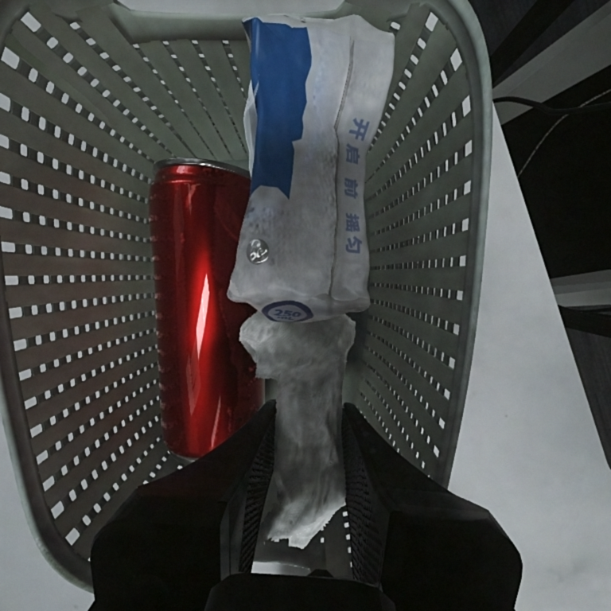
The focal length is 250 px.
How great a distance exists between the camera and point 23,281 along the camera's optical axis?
89mm

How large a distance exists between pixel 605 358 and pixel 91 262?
4.809 ft

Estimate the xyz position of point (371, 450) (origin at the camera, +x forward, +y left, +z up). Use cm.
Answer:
(7.6, -2.0, -4.4)

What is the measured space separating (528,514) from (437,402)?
20.1 centimetres

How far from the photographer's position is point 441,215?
90 millimetres

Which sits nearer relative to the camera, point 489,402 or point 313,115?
point 313,115

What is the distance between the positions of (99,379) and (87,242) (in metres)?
0.07

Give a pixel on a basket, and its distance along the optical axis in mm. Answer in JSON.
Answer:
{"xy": [110, 18], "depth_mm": 79}

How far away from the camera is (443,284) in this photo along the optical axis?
0.09 metres

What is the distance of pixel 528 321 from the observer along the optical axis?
168 mm

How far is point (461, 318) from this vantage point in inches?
3.13

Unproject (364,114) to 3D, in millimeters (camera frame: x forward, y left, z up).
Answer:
(58, -14, 44)

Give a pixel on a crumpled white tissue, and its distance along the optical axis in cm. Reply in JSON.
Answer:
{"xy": [306, 372], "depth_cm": 10.2}

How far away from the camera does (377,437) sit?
0.275 ft

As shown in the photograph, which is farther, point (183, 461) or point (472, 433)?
point (472, 433)

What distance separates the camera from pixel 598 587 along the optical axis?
197mm

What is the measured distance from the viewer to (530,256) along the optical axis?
16.2 centimetres

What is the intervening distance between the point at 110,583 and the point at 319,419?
0.216 feet

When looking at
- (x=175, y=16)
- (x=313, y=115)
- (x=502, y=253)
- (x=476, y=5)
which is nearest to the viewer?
(x=313, y=115)
